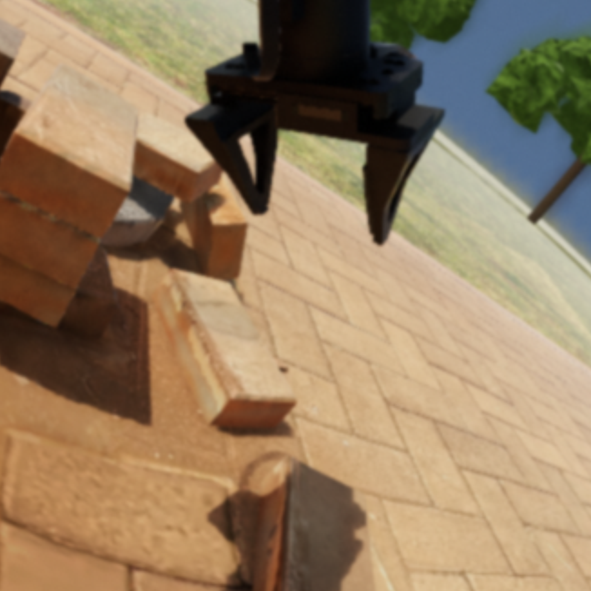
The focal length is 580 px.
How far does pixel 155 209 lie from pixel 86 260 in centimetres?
35.5

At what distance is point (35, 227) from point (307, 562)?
0.337m

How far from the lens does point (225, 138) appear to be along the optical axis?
12.20 inches

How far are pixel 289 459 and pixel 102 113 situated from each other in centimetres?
36.1

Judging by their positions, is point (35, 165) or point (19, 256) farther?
point (19, 256)

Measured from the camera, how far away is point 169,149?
71.3 centimetres

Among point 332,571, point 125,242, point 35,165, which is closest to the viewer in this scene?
point 35,165

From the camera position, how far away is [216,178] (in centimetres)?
78.2

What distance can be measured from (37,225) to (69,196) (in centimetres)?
3.6

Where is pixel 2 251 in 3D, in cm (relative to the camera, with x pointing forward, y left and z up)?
(41.1, 22.7, 3.2)

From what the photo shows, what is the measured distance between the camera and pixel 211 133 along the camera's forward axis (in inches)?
12.03

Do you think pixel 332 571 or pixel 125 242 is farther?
pixel 125 242

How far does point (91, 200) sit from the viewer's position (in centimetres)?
40.5

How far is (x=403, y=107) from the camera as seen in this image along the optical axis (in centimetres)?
27.3

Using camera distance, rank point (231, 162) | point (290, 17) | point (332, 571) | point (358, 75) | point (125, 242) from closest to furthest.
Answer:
point (290, 17)
point (358, 75)
point (231, 162)
point (332, 571)
point (125, 242)

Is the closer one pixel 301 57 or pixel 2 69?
pixel 301 57

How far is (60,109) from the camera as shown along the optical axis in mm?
428

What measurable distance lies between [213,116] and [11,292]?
0.833ft

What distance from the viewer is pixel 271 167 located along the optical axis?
357 mm

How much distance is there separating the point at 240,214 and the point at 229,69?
1.643 ft

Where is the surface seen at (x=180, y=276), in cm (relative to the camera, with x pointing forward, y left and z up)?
(67.5, 13.6, 2.2)

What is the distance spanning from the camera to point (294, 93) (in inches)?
10.54

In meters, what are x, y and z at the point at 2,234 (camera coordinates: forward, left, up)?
(0.402, 0.223, 0.044)
